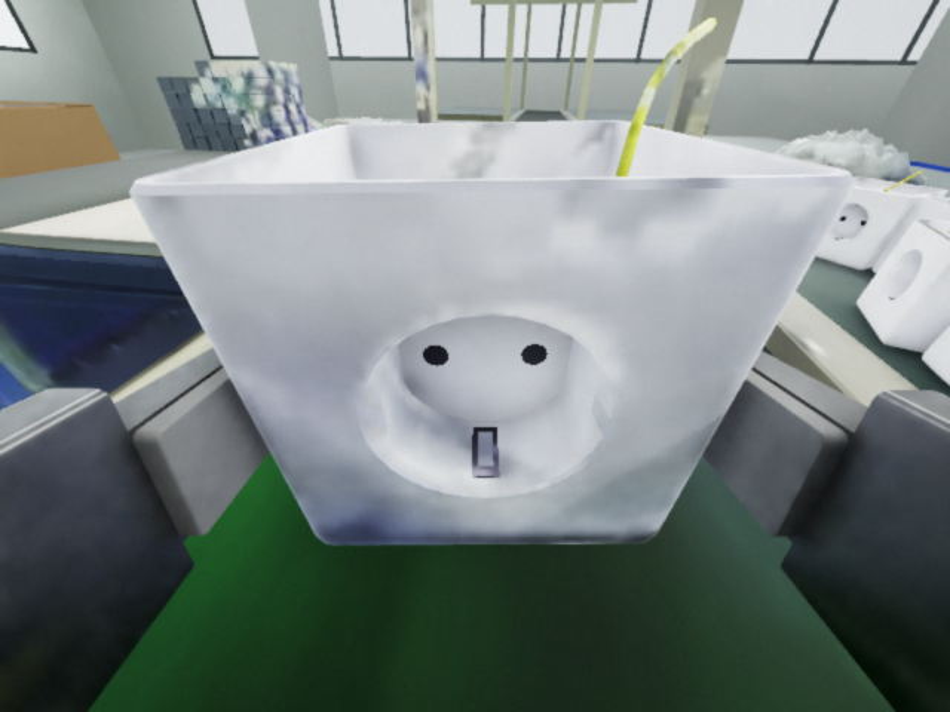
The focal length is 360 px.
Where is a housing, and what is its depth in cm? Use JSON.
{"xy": [388, 392], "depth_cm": 6.1}
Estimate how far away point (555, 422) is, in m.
0.072
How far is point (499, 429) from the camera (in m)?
0.078
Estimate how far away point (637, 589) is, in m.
0.154
